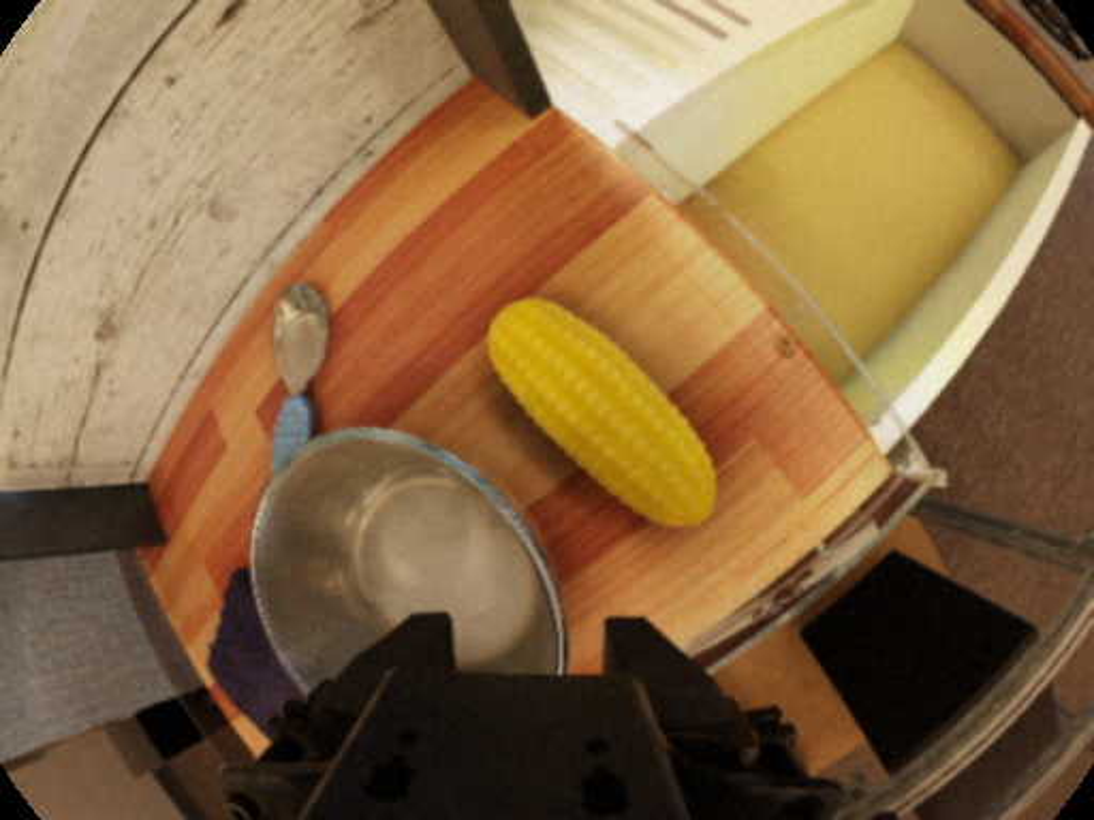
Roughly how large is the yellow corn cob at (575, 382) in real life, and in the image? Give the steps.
Actual span ~ 8.7 cm
Endpoints: (502, 309), (709, 516)
Span in the image = sqrt((709 - 502)**2 + (516 - 309)**2) = 293 px
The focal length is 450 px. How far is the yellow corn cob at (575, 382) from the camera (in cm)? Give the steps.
Depth = focal length * actual span / span in the image = 450 * 8.7 / 293 = 13.4 cm
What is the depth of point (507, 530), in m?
0.157
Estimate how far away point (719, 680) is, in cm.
45.9
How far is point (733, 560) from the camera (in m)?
0.140
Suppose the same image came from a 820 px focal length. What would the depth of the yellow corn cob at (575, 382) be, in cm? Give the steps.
Depth = focal length * actual span / span in the image = 820 * 8.7 / 293 = 24.3 cm
